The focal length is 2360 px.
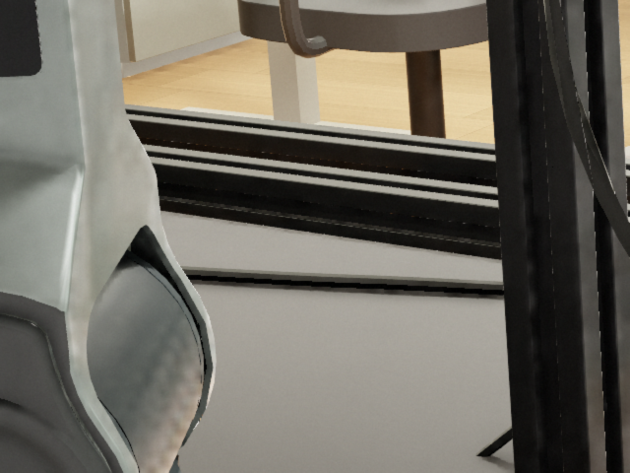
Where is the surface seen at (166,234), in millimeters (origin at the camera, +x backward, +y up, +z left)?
(-1208, 1, 76)

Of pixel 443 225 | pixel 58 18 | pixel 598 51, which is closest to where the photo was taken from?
pixel 58 18

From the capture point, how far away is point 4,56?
0.44 metres

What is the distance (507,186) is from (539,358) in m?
0.06

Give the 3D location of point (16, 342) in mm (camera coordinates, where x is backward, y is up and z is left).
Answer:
(-433, -19, 55)

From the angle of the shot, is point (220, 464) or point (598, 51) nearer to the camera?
point (598, 51)

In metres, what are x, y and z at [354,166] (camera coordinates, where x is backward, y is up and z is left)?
(-1.269, 0.038, -0.021)

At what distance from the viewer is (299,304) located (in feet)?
3.53

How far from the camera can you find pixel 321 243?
1167 millimetres

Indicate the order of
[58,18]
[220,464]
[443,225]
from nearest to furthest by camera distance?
[58,18] < [220,464] < [443,225]

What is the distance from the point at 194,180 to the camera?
4.067 feet

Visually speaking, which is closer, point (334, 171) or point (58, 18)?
point (58, 18)

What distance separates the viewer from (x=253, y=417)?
93.6cm

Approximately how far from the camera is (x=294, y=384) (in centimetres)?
97.0

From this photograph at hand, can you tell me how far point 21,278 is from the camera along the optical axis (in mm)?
435

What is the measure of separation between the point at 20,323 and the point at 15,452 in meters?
0.03

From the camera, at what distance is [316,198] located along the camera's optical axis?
1.19 m

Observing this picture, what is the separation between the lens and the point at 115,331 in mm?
477

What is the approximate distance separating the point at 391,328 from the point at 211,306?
9.6 centimetres

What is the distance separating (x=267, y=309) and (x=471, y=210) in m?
0.12

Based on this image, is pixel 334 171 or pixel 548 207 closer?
pixel 548 207

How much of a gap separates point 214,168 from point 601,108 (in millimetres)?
511

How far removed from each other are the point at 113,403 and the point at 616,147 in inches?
12.93
